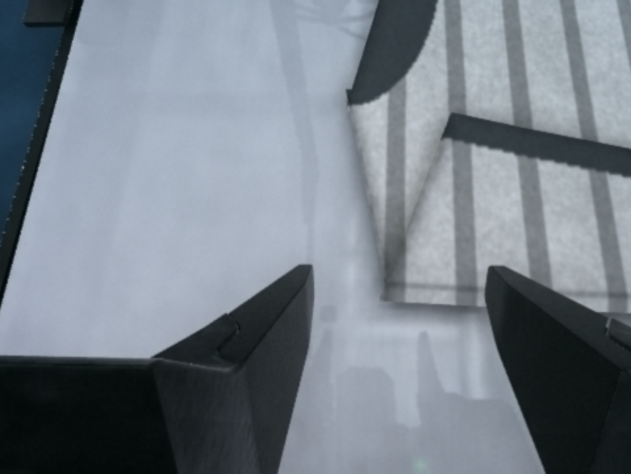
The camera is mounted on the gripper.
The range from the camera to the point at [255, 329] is 77 mm.
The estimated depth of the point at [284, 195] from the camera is 187 mm.
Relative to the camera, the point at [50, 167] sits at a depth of 200 mm.
